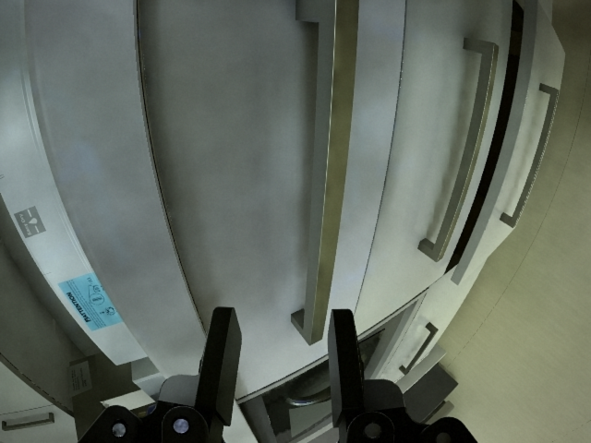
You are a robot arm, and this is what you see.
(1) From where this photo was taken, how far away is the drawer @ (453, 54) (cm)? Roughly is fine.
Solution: 18 cm
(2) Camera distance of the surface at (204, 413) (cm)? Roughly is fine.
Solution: 6 cm
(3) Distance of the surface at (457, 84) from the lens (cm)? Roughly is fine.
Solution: 20 cm
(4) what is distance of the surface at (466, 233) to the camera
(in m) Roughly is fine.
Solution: 0.47 m
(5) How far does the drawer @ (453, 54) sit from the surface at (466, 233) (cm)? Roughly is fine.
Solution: 38 cm
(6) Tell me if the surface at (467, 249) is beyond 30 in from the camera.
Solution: nope
